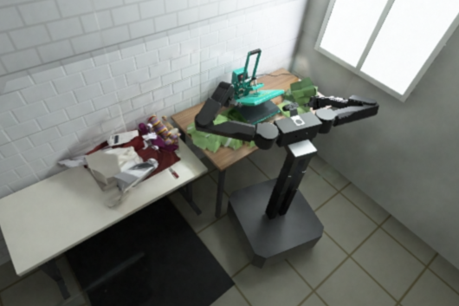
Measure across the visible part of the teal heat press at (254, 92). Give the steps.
Physical span ≈ 42.6 cm
Endpoints: (241, 67), (268, 117)
Span in pixels = √((268 − 241)² + (117 − 67)²) = 57 px
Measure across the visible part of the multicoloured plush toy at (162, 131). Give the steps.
Physical span ≈ 26.4 cm
Endpoints: (147, 120), (177, 142)
Span in pixels = √((177 − 147)² + (142 − 120)²) = 37 px
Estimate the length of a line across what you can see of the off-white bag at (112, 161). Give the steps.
Physical span ≈ 34.0 cm
Endpoints: (92, 176), (133, 147)
Span in pixels = √((133 − 92)² + (176 − 147)²) = 50 px
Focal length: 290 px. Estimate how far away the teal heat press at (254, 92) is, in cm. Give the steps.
Distance = focal length × physical span ÷ span in pixels = 290 × 42.6 ÷ 57 = 216.7 cm
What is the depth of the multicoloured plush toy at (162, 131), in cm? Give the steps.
Distance = focal length × physical span ÷ span in pixels = 290 × 26.4 ÷ 37 = 206.9 cm
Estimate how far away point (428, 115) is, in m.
2.001
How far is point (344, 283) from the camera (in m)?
2.203
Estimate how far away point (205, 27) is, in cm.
185.2
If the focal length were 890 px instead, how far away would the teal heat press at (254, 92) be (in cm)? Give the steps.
Distance = focal length × physical span ÷ span in pixels = 890 × 42.6 ÷ 57 = 665.2 cm
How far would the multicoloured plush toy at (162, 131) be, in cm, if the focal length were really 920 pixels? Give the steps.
Distance = focal length × physical span ÷ span in pixels = 920 × 26.4 ÷ 37 = 656.4 cm
